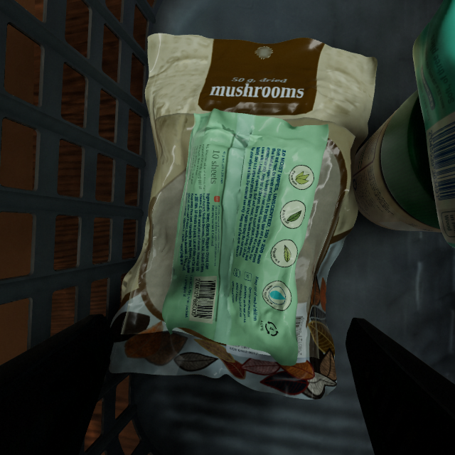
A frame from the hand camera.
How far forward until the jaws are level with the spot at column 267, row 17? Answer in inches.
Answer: 6.4 inches forward.
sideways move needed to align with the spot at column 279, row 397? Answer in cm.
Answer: 3.2 centimeters to the right.
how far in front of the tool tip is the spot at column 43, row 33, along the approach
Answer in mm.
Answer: It's 65 millimeters.
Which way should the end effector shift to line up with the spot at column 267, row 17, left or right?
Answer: Looks like right.
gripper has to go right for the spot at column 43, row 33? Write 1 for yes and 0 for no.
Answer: 0
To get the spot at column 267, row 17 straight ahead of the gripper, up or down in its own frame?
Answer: The gripper should go up.
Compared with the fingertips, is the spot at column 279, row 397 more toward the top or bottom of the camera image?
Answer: The spot at column 279, row 397 is nearer the bottom of the camera image than the fingertips.
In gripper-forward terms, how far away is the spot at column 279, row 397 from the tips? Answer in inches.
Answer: 1.5 inches forward.
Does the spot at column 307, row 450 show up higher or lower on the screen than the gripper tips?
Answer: The spot at column 307, row 450 is lower in the image.
